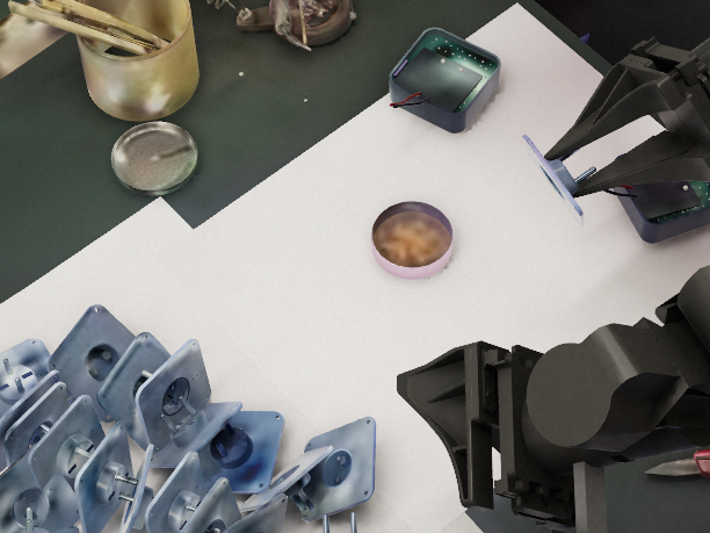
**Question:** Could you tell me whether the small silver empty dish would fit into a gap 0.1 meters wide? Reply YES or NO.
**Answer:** YES

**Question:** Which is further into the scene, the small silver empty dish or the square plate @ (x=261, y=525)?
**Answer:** the small silver empty dish

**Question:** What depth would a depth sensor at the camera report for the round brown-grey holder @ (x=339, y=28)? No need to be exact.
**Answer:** 1.6 meters

